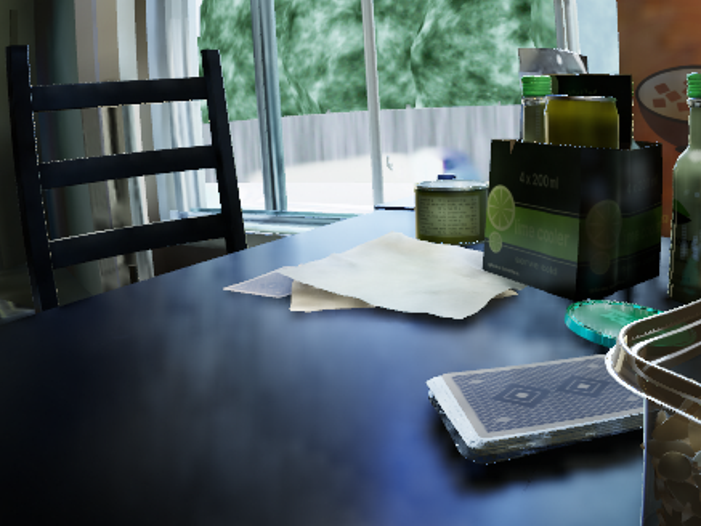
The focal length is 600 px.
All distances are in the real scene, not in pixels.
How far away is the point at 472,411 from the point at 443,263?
0.280 meters

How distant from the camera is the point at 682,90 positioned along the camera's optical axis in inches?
22.18

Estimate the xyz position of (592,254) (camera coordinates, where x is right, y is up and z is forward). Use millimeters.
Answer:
(174, 6, 406)

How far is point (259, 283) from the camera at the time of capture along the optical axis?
1.647 ft

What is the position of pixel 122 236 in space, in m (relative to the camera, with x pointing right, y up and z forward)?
(-0.386, 0.045, 0.962)

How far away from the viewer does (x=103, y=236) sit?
0.939m

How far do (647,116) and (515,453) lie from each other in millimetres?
519

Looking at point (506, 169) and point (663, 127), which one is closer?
point (506, 169)

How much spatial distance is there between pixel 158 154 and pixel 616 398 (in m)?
0.918

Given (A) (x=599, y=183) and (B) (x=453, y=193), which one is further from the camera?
(B) (x=453, y=193)

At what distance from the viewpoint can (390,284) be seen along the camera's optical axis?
453 mm

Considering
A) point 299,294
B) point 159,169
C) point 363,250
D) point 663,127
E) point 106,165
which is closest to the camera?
point 299,294

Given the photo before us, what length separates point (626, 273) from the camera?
1.406 ft

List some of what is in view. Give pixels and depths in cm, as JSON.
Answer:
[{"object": "white napkin", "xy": [416, 265], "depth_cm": 50.9}, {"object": "chair", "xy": [121, 238], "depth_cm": 96.0}, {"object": "green cardboard bottle caddy", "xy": [605, 218], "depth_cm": 40.1}, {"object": "yellow can", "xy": [570, 111], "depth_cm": 39.1}]

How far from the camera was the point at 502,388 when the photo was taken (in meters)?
0.253

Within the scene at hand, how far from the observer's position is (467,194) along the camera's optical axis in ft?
1.988

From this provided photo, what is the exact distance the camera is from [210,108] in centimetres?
103.8

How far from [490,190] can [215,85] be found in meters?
0.704
